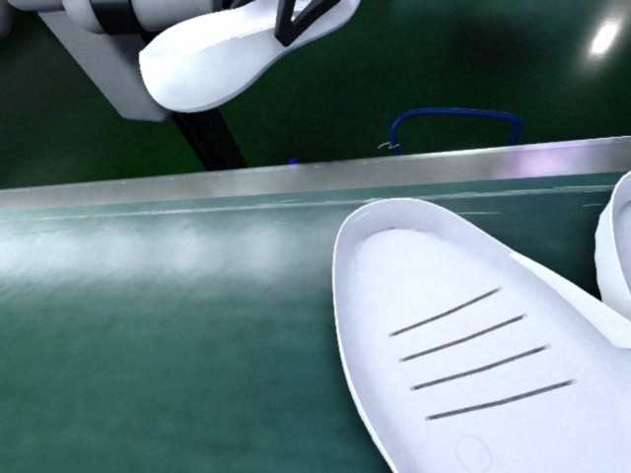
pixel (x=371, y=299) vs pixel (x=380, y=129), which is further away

Pixel (x=380, y=129)

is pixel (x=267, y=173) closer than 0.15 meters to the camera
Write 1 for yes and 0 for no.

0

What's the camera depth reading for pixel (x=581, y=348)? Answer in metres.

0.117 meters

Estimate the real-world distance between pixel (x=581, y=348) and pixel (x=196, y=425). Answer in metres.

0.161 meters

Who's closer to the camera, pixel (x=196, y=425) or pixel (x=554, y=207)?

Pixel (x=196, y=425)

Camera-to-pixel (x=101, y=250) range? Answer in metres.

0.213 meters

